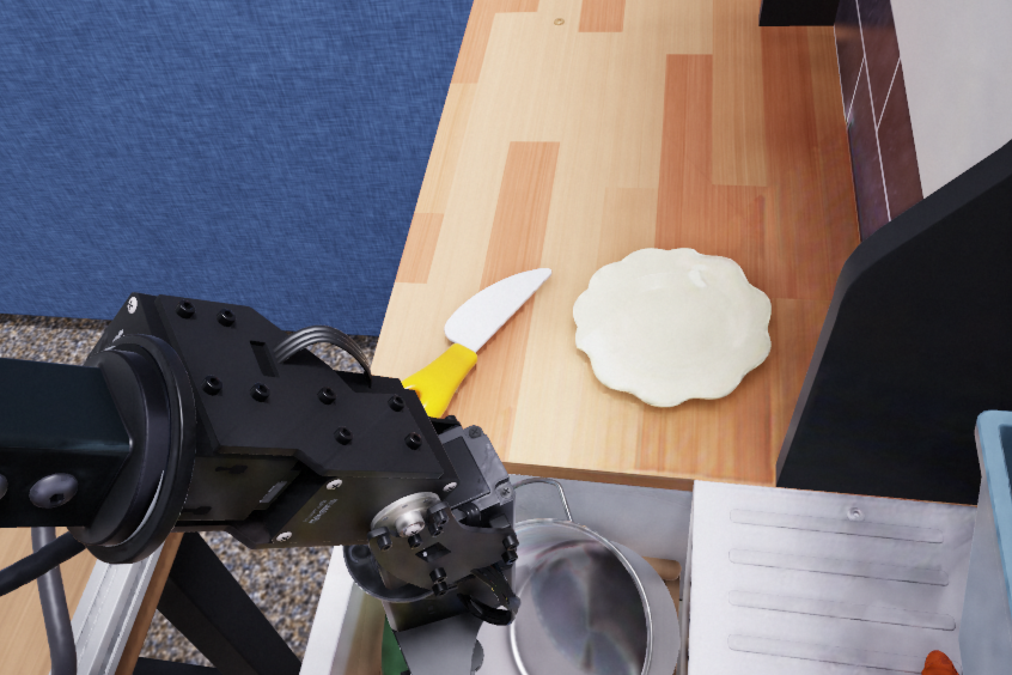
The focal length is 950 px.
For a two-finger grasp, how wide is the plate in inches? Format: JSON
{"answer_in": 3.5}
distance from camera to the knife in inches? Format: JSON
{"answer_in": 19.4}
How far away from the viewer does the plate sit in inches? Format: JSON
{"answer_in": 18.6}
